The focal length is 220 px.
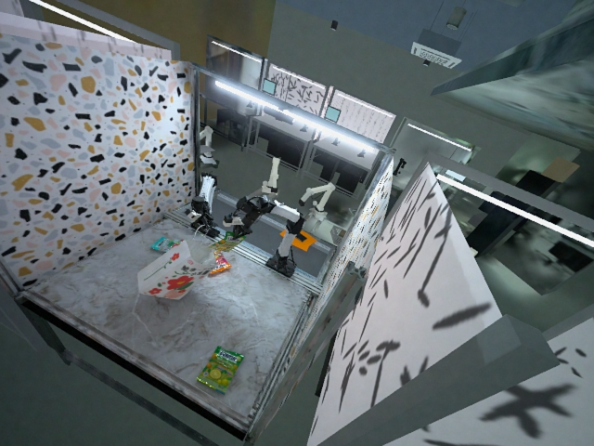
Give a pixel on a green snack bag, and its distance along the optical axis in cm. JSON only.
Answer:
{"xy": [225, 242], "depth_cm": 114.5}

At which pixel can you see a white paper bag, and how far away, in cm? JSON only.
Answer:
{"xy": [188, 268], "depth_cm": 104.1}

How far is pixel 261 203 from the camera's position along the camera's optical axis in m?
1.102

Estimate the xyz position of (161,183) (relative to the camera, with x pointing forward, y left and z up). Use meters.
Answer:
(1.553, 0.882, 0.264)

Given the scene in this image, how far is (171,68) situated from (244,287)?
1302 mm

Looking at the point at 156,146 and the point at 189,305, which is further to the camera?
the point at 156,146

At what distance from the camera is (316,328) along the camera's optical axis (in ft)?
1.274

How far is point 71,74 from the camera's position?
0.965m

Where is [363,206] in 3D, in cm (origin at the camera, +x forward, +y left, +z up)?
(133.3, -42.8, 10.3)

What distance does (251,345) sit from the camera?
1098 mm

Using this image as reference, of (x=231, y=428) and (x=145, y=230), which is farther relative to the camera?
(x=145, y=230)

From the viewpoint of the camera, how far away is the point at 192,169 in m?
1.738

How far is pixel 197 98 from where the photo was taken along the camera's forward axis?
4.845 feet

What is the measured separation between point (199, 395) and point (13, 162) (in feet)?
3.707

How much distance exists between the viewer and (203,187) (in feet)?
4.568

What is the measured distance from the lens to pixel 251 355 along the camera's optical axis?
3.481 ft

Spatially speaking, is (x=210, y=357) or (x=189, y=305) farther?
(x=189, y=305)

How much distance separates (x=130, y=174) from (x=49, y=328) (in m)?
0.909

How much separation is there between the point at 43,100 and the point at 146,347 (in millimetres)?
1041
